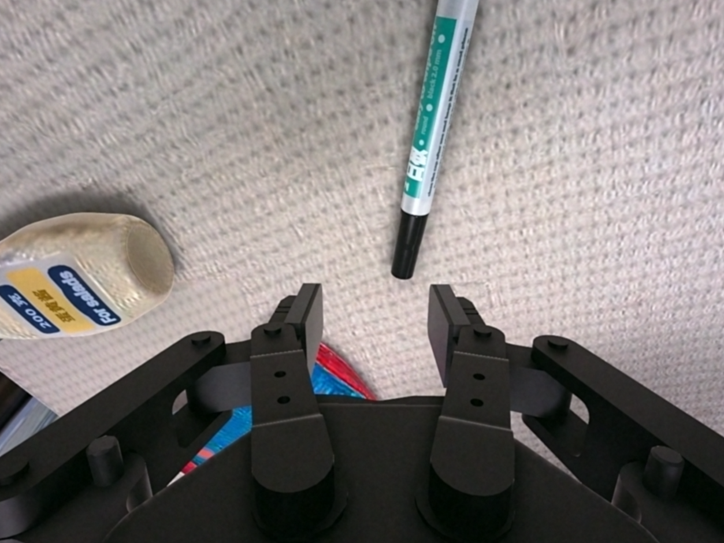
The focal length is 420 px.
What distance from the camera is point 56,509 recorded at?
0.07 metres

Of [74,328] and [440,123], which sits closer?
[440,123]

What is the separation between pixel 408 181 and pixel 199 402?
15.2 cm

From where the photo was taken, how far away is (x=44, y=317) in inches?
9.31

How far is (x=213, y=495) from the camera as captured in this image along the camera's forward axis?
0.07 m

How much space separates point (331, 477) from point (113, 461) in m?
0.04

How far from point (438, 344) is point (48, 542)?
10.7cm

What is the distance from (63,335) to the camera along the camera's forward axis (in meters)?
0.25

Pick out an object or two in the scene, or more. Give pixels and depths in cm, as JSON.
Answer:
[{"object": "cream mayonnaise bottle", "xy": [92, 267], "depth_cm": 21.7}, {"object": "black marker cap", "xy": [403, 249], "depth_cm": 24.0}]

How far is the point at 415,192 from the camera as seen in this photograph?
0.22 meters

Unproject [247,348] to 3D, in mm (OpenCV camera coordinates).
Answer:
(-32, 22, 117)

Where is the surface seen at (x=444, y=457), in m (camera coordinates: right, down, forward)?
(0.012, 0.028, 0.062)

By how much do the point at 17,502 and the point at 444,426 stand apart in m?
0.07

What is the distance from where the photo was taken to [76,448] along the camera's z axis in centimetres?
7.4

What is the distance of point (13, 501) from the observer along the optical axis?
0.211ft

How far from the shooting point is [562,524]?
6.1 cm

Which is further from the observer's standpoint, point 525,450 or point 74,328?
point 74,328

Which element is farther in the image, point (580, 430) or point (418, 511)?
point (580, 430)
